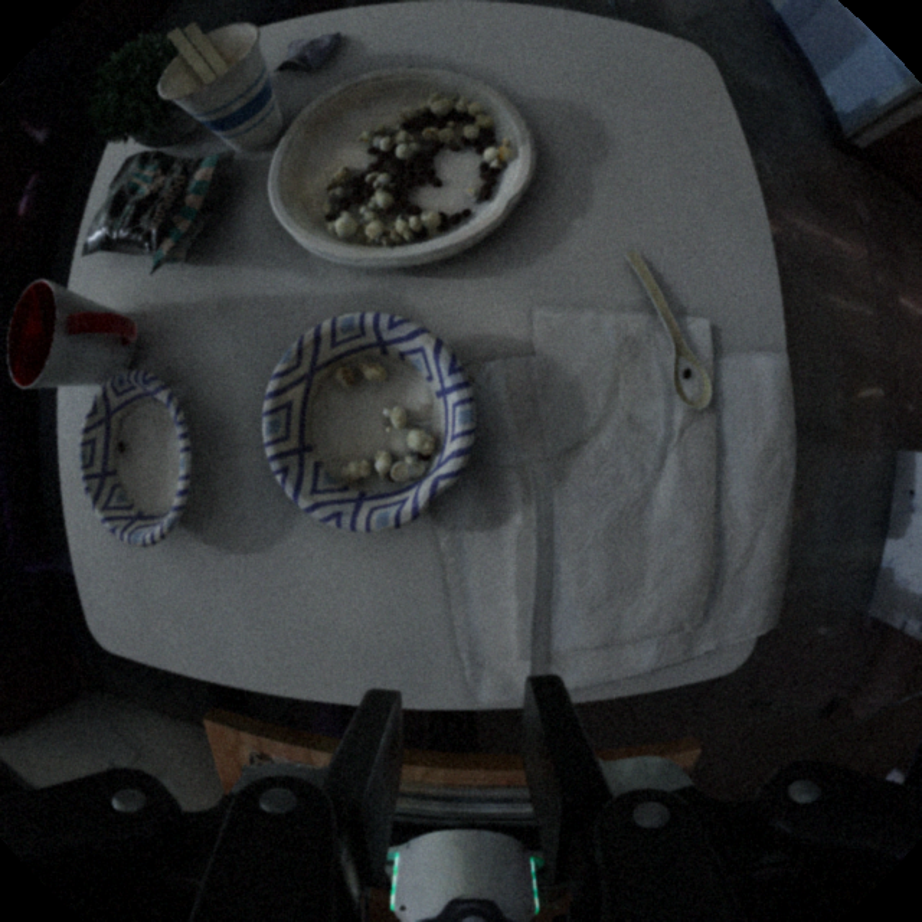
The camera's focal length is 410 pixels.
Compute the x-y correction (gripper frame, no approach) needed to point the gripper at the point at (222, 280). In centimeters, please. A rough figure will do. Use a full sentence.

Aligning the claw with the point at (222, 280) in gripper coordinates takes 21 cm left and 22 cm up.

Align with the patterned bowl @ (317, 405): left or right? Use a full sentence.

The lateral correction needed for the patterned bowl @ (317, 405) is to the left.

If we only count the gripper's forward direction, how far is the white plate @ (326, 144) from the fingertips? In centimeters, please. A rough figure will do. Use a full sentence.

The remaining forward travel before the fingers are even with the white plate @ (326, 144) is 19 cm.

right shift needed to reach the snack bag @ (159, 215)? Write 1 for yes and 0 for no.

0

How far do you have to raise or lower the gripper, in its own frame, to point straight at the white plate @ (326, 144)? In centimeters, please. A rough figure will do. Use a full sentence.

The gripper's vertical error to the white plate @ (326, 144), expressed in its own frame, is 34 cm up.

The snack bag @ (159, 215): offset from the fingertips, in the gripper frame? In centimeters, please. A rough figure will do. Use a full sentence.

The TCP reaches the snack bag @ (159, 215) after a tool-frame translation of 26 cm left, 27 cm up and 16 cm forward.

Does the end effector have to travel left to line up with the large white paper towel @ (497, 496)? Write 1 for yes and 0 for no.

0

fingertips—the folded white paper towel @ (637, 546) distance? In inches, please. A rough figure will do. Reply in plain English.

Straight-line range from the fingertips to the folded white paper towel @ (637, 546): 11 in.

